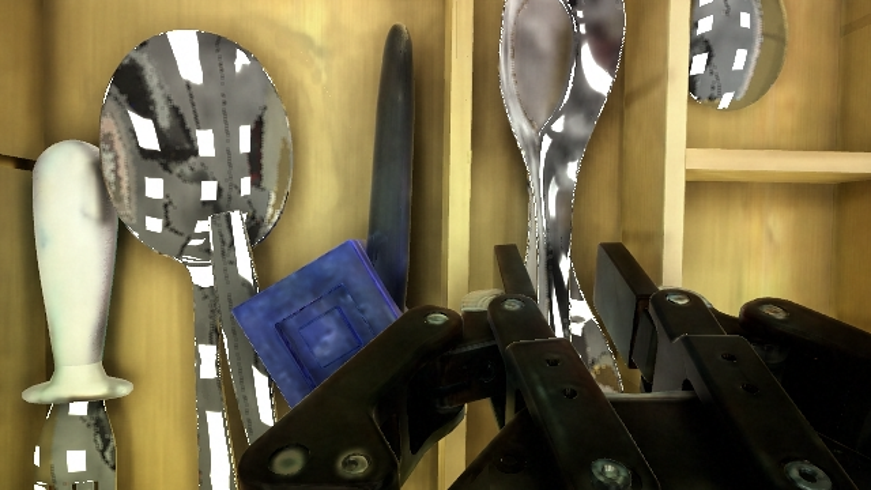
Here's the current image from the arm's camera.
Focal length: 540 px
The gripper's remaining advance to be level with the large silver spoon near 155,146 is 1 inch.
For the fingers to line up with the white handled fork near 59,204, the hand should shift 6 inches to the left.
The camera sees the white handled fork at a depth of 7 inches.
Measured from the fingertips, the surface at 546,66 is 3 inches away.
